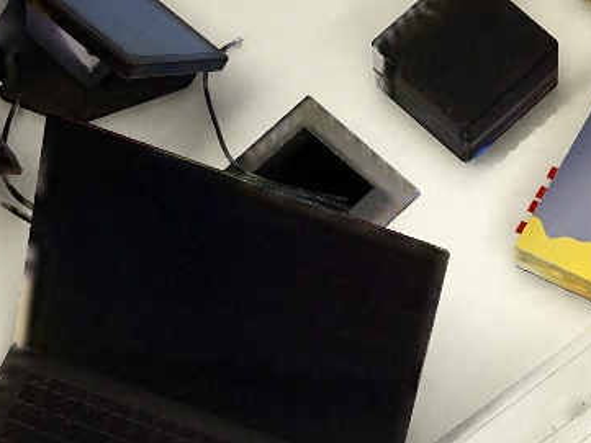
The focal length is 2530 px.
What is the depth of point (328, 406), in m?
2.051
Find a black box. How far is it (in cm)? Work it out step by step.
Pixel: (454, 69)
Edges: (411, 7), (521, 117)
Span in the image = √((521 − 411)² + (117 − 7)²) = 156 px
True span ≈ 13.4 cm
Distance = focal length × true span ÷ span in the image = 2530 × 13.4 ÷ 156 = 217.3 cm
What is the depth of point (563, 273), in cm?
211.9
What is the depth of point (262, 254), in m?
2.004
